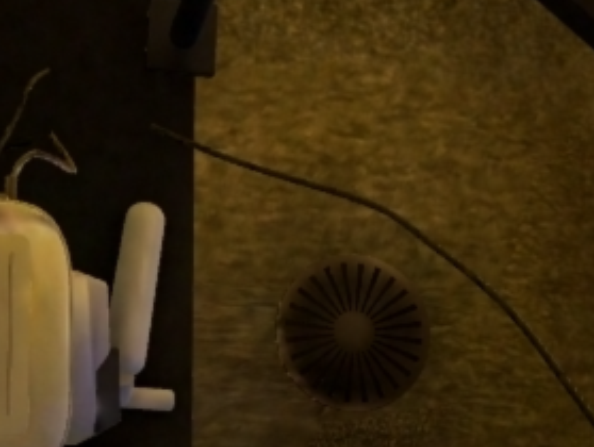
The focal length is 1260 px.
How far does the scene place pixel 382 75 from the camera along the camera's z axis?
6.137 ft

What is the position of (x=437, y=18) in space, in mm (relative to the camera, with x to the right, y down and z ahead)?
(202, -298, 1911)

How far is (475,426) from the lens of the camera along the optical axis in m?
1.790

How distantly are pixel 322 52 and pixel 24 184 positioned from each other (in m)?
0.949

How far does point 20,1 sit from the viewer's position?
996 mm

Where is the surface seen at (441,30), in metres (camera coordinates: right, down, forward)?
(0.208, -0.279, 1.908)

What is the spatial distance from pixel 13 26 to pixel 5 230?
12.08 inches

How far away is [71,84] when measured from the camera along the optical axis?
0.991 m

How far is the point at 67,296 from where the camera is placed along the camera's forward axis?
2.414 feet

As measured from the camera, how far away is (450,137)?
1.875m

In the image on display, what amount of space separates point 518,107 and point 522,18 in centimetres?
13.7

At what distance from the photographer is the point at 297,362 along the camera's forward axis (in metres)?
1.744

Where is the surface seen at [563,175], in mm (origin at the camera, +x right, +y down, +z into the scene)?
(384, -67, 1904)

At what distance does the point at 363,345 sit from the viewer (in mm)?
1772

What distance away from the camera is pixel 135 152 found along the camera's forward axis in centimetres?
99.2
